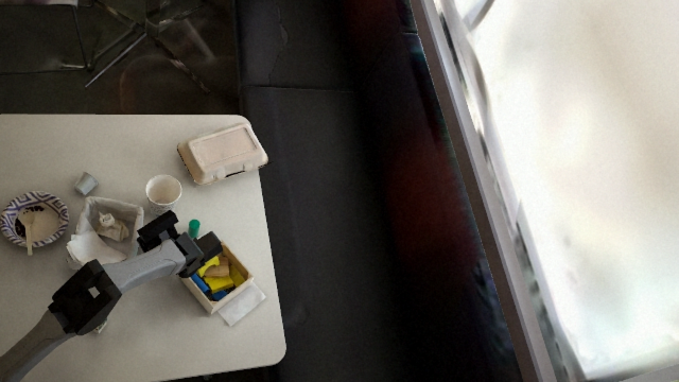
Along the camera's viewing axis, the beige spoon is 149 centimetres out.
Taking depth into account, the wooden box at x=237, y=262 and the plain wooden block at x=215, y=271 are 6 centimetres apart.
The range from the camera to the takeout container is 163 centimetres.
